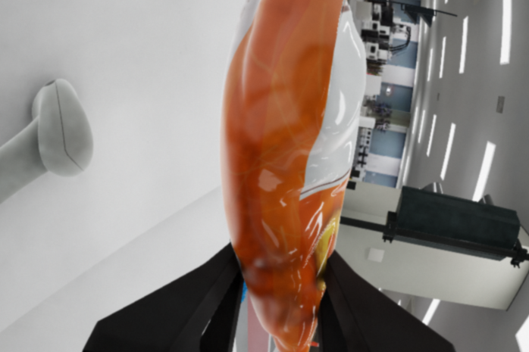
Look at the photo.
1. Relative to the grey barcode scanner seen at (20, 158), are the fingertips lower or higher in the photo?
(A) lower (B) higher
(A)
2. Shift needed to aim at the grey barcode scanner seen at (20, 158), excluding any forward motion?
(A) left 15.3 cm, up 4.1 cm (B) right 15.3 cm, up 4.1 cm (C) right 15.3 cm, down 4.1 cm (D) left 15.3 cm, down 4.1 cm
(A)
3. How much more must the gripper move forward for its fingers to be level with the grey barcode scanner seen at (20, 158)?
1.1 cm
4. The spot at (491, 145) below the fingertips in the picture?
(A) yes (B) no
(B)
